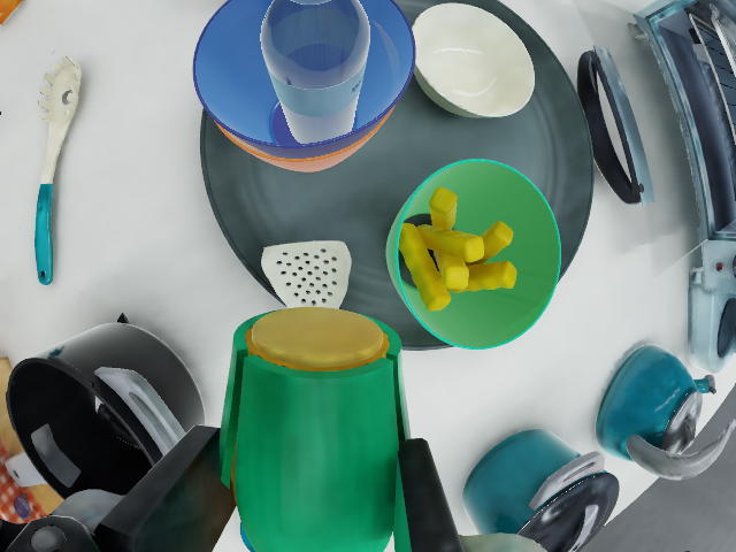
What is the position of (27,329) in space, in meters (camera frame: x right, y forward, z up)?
(-0.276, 0.167, -0.043)

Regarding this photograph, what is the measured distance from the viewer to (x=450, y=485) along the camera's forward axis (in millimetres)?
233

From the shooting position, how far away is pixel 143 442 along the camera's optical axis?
0.355 feet

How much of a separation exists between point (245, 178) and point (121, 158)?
9.9 centimetres

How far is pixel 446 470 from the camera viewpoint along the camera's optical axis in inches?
9.08

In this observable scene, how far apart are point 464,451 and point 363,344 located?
230mm

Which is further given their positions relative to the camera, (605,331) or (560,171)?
(605,331)

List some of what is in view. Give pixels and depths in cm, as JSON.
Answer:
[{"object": "toy fry", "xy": [446, 209], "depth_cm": 14.7}, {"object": "toy corn cob", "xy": [340, 409], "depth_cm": 4.7}, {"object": "teal toy kettle", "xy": [685, 436], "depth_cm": 17.9}, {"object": "white bowl", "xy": [457, 37], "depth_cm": 18.0}]

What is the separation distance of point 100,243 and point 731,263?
0.555 meters

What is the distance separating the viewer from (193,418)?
0.161m

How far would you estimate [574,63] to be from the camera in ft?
0.713

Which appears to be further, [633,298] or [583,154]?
[633,298]

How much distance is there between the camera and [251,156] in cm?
17.9

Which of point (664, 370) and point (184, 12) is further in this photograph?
point (664, 370)

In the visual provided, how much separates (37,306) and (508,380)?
0.373 m

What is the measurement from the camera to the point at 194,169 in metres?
0.183

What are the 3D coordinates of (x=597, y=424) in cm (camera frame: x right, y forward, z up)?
(22.2, 24.7, -14.4)

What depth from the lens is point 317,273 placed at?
156mm
